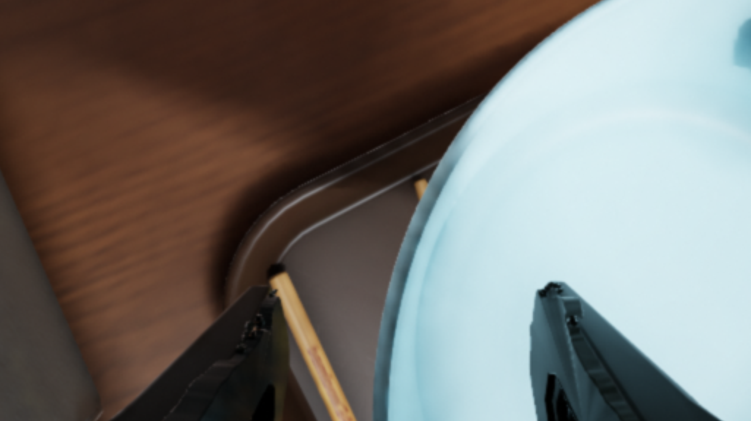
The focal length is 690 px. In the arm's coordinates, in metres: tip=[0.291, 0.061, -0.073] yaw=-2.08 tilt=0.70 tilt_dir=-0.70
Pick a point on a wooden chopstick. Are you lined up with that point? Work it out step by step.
Wooden chopstick: at (346, 414)
Spot straight below the gripper: (409, 314)
Gap right in the image ~ 0.005 m, ignoring height (the point only appears left of the landing spot because of the viewpoint)
Gap up in the image ~ -0.051 m
Image right, in the arm's axes = (cos(yaw), sin(yaw)) = (cos(-2.08), sin(-2.08)) = (-0.487, -0.873)
Image up, in the arm's axes = (-sin(yaw), cos(yaw)) = (0.873, -0.487)
Move = gap right * image right + gap up * image up = 0.005 * (-0.487, -0.873) + (-0.051) * (0.873, -0.487) = (-0.047, 0.020) m
New position = tip + move = (0.291, 0.061) + (-0.047, 0.020) = (0.244, 0.081) m
Length of the move = sqrt((-0.047)**2 + 0.020**2) = 0.051 m
Lined up (within 0.02 m)? 0.051 >= 0.02, so no
